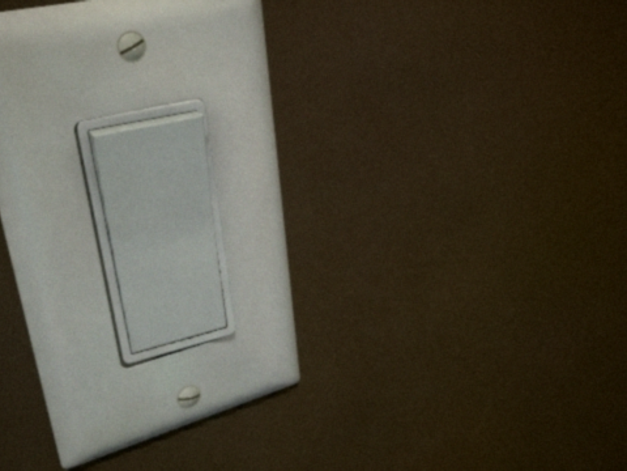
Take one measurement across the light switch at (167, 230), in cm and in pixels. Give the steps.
Actual size ≈ 2.7 cm
Endpoints: (109, 242), (214, 222)
Size in pixels = sqrt((214 - 109)^2 + (242 - 222)^2) = 107 px
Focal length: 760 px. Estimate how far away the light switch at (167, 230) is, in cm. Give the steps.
Distance from the camera = focal length * actual size / size in pixels = 760 * 2.7 / 107 = 19.2 cm
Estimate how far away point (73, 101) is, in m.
0.176
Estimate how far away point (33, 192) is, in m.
0.178
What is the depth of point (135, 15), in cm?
17.8
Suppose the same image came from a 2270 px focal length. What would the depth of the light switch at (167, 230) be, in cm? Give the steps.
Distance from the camera = focal length * actual size / size in pixels = 2270 * 2.7 / 107 = 57.3 cm
